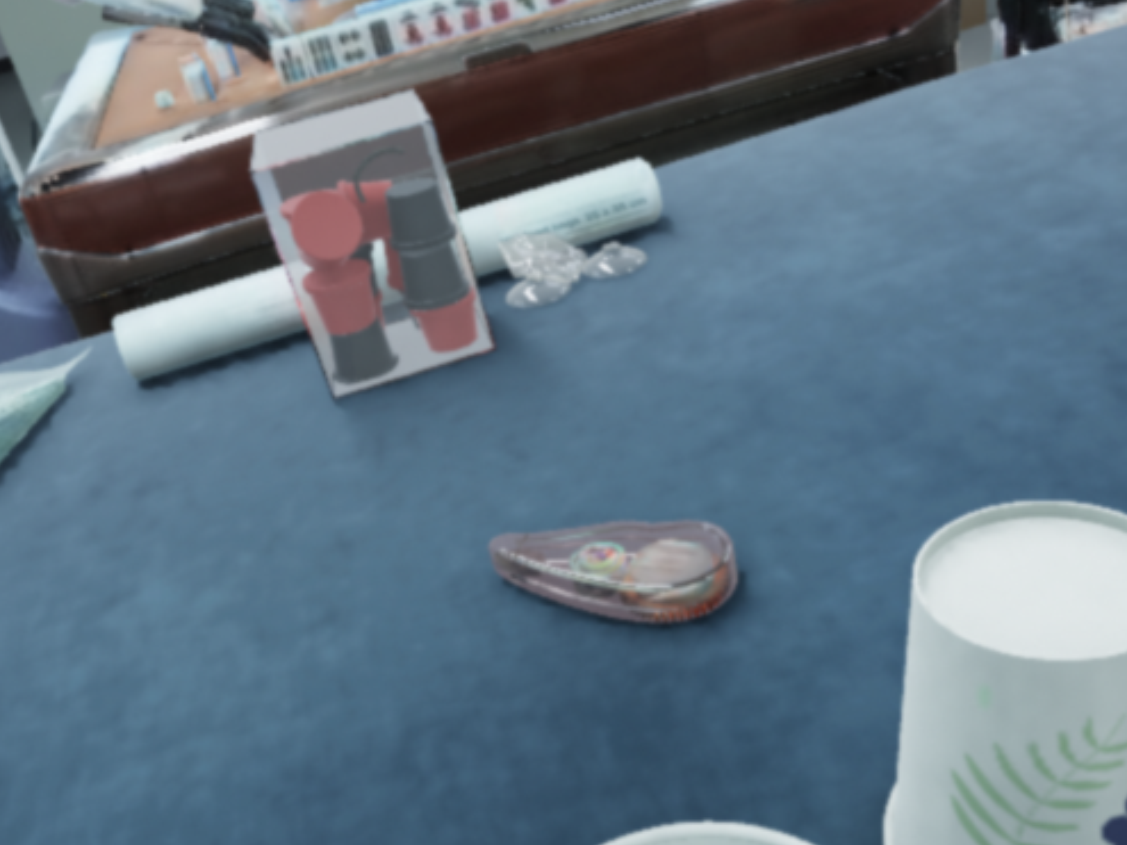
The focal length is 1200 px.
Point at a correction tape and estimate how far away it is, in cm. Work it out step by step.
Location: (650, 584)
Endpoints: (496, 571), (737, 571)
Apparent size = 737 - 496 = 241 px
Actual size ≈ 8.5 cm
Depth = focal length * actual size / apparent size = 1200 * 8.5 / 241 = 42.3 cm
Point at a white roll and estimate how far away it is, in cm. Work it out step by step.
Location: (169, 333)
Endpoints: (198, 291), (218, 357)
Apparent size = sqrt((218 - 198)^2 + (357 - 291)^2) = 69 px
Actual size ≈ 3.7 cm
Depth = focal length * actual size / apparent size = 1200 * 3.7 / 69 = 64.3 cm
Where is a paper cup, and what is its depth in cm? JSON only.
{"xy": [1093, 764], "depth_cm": 23.8}
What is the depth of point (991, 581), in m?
0.258
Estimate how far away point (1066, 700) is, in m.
0.233
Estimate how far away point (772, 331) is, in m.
0.545
